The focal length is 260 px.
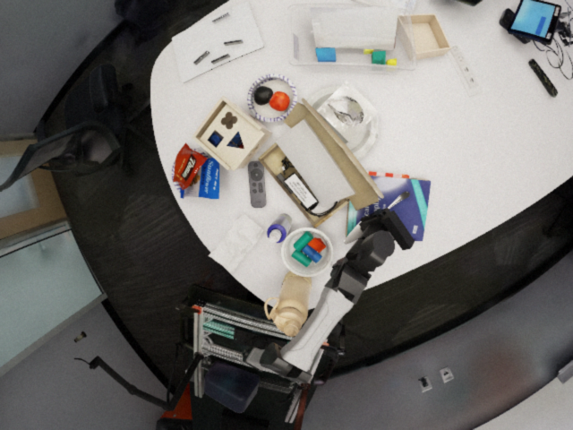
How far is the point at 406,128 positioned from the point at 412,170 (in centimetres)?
12.8

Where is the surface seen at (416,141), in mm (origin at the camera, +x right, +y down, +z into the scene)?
(391, -222, 687)

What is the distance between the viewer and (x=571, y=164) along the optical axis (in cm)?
57.8

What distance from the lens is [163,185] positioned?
5.495ft

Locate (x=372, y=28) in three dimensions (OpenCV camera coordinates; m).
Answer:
(0.239, -0.516, 0.556)

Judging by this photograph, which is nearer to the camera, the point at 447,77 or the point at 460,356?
the point at 447,77

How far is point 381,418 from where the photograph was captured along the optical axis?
3.853 ft

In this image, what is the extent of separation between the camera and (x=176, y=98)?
0.76 m

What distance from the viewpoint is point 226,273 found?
175.1 centimetres

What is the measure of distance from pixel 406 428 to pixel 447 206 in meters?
1.31

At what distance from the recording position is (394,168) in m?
0.72

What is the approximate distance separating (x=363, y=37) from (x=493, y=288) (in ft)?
6.48

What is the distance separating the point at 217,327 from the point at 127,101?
3.918 ft

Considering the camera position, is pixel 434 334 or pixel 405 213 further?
pixel 434 334

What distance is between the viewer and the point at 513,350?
1.01 m

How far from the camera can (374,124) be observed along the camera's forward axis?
68.1cm

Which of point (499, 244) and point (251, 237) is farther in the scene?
point (499, 244)
